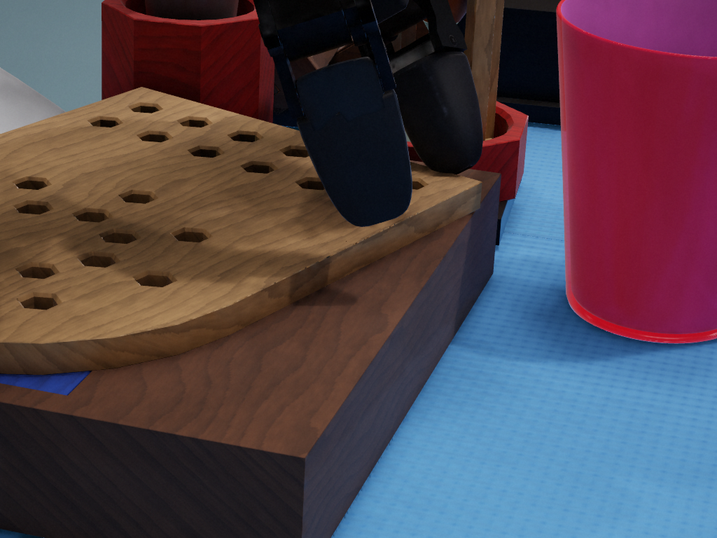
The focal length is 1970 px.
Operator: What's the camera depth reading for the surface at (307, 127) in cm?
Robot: 46.4 cm.
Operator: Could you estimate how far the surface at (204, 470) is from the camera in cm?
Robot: 41.6 cm.
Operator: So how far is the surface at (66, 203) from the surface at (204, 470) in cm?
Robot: 12.2 cm.
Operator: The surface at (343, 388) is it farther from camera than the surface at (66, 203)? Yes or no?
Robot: No.
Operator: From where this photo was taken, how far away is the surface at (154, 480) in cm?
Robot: 42.1 cm.
